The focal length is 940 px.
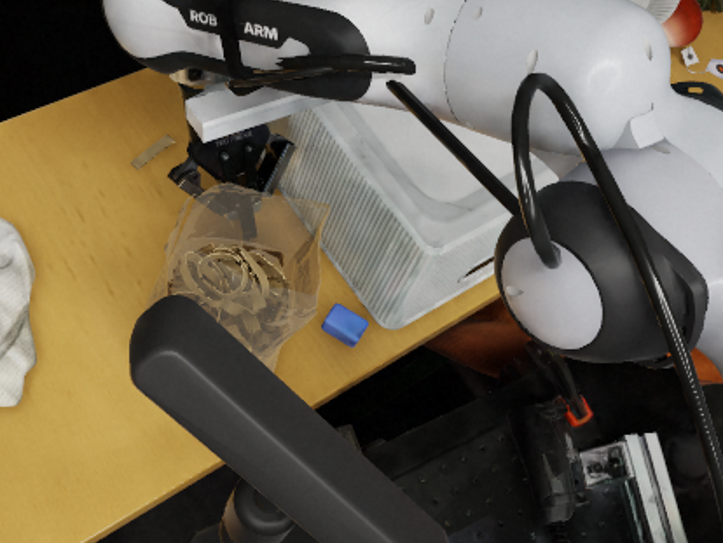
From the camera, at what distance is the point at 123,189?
41.16 inches

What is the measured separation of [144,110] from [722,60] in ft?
2.757

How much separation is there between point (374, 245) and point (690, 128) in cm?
46.9

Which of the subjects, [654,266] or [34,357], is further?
[34,357]

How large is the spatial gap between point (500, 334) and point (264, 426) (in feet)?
3.211

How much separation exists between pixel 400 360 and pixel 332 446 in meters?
1.491

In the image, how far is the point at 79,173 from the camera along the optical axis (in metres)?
1.041

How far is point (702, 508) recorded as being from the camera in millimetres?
1036

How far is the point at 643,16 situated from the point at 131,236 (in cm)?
64.9

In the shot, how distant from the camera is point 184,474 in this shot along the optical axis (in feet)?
3.018

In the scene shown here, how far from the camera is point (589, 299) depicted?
1.621ft

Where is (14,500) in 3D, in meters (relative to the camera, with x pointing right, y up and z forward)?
(-0.323, -0.213, 0.871)

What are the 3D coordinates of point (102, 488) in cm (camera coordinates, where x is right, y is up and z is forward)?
(-24.8, -20.7, 89.5)

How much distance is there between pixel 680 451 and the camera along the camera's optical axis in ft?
3.483

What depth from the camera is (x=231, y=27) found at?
628 mm

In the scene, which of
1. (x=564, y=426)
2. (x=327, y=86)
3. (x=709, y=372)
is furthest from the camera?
(x=709, y=372)

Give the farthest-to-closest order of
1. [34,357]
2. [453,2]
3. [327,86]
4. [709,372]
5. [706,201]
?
[709,372], [34,357], [327,86], [453,2], [706,201]

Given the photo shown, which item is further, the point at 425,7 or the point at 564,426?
the point at 564,426

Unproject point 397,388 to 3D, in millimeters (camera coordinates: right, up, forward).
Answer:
(64, -208, 1670)

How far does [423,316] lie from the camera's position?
3.492 feet

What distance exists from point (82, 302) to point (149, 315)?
65.6 centimetres

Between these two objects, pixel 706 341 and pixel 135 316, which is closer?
pixel 706 341

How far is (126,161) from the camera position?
1063 mm
